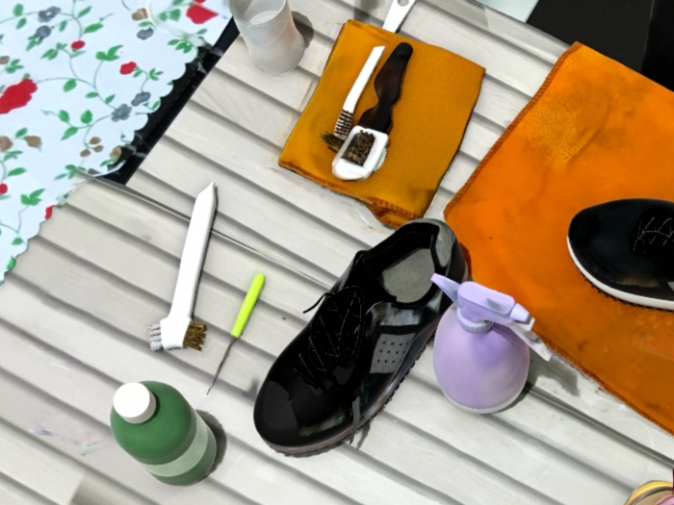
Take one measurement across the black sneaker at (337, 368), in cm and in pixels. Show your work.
Physical size ≈ 24.2 cm
Opposite edges: (279, 451), (442, 221)
Size in the image = √((442 − 279)² + (451 − 221)²) = 282 px
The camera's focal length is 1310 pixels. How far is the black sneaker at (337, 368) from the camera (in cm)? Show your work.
Distance from the camera = focal length × physical size ÷ size in the image = 1310 × 24.2 ÷ 282 = 112.4 cm
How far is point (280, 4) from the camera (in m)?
1.245
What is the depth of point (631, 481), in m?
1.148
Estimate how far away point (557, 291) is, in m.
1.202
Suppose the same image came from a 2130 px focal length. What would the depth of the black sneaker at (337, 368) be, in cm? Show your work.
Distance from the camera = focal length × physical size ÷ size in the image = 2130 × 24.2 ÷ 282 = 182.8 cm
